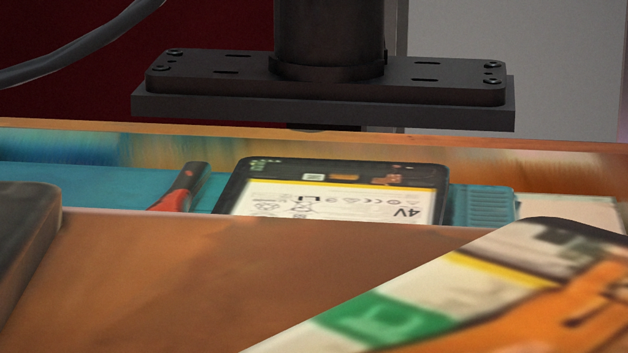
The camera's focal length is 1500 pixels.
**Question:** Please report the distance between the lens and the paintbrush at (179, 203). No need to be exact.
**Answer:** 66 centimetres.

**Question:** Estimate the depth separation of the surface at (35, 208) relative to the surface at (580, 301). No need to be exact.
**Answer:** 5 centimetres.

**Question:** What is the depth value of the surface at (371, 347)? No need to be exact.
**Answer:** 28 centimetres.

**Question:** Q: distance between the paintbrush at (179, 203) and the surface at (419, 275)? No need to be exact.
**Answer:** 35 centimetres.

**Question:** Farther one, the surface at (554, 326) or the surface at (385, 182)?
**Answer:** The surface at (385, 182).

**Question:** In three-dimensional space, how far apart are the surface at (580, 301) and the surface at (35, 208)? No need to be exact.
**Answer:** 13 centimetres.

